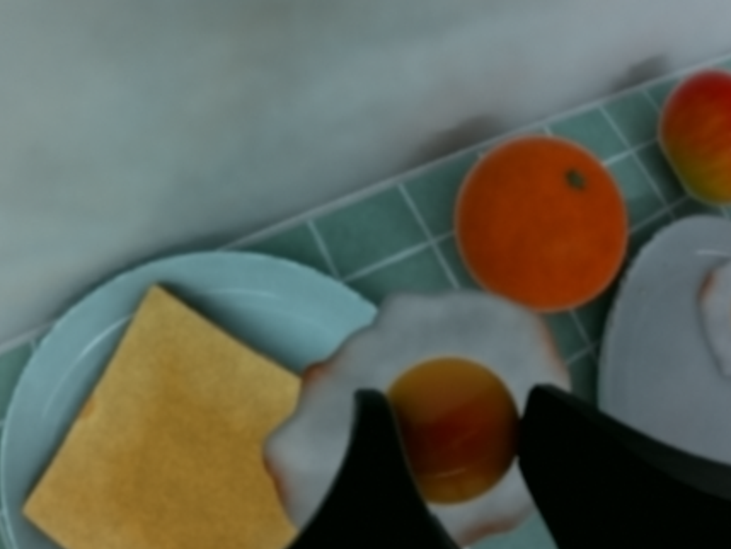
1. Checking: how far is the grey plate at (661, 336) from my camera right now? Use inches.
8.9 inches.
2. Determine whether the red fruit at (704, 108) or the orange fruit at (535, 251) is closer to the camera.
The orange fruit.
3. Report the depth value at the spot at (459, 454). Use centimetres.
11.0 centimetres.
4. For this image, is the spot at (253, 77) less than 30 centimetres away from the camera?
Yep.
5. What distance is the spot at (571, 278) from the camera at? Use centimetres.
17.5 centimetres.
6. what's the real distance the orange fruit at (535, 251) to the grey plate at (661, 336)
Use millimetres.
111 millimetres.
